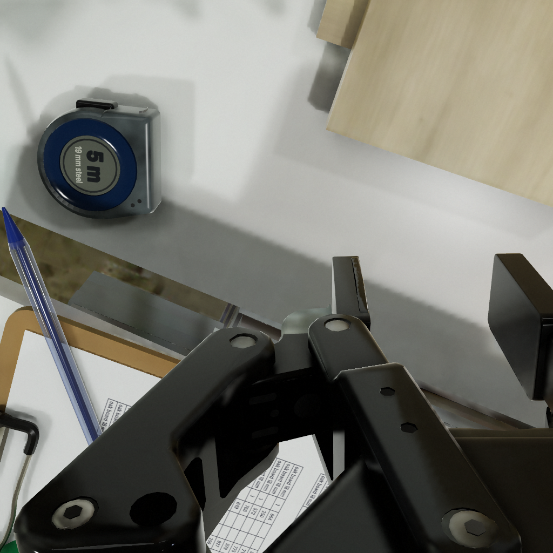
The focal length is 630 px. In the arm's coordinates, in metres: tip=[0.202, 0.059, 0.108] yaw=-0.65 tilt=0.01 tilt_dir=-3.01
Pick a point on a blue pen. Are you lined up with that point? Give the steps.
Blue pen: at (78, 390)
Going straight down, the gripper lands at: (368, 138)
Error right in the image ~ -0.134 m
Error up in the image ~ -0.082 m
Image right, in the arm's axes = (cos(yaw), sin(yaw)) = (cos(-0.65), sin(-0.65)) = (0.796, -0.605)
Image up, in the arm's axes = (-sin(yaw), cos(yaw)) = (0.605, 0.796)
Move = error right * image right + error up * image up = -0.134 * (0.796, -0.605) + (-0.082) * (0.605, 0.796) = (-0.156, 0.016) m
New position = tip + move = (0.202, 0.059) + (-0.156, 0.016) = (0.046, 0.075) m
Distance to move = sqrt((-0.156)**2 + 0.016**2) = 0.157 m
Lined up (within 0.02 m)? 0.157 >= 0.02, so no
